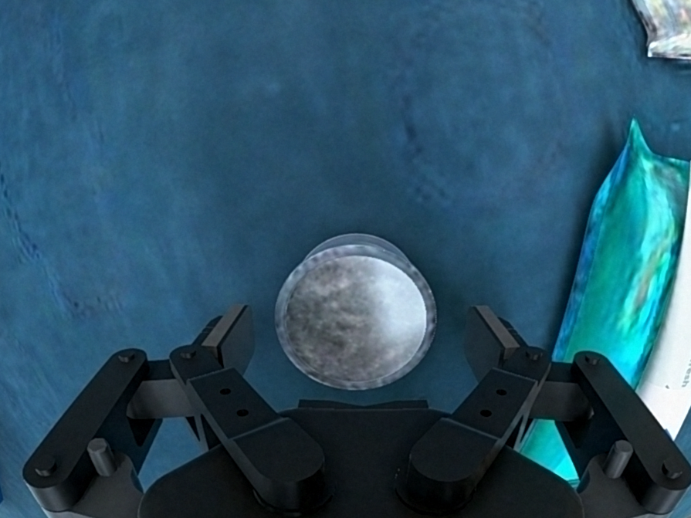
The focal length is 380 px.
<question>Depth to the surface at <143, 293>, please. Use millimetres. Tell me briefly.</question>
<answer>The z-distance from the camera to the surface at <143, 293> is 175 millimetres.</answer>
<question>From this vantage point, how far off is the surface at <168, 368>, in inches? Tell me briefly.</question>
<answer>Along the camera's viewing axis, the surface at <168, 368> is 4.0 inches out.</answer>
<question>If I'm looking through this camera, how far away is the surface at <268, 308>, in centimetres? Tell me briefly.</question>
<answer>Along the camera's viewing axis, the surface at <268, 308> is 17.4 centimetres out.</answer>
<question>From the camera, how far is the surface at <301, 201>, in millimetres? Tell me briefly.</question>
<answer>The surface at <301, 201> is at a depth of 160 millimetres.</answer>
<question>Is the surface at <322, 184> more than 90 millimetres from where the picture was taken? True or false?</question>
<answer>true</answer>
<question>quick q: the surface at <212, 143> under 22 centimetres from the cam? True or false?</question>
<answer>true</answer>
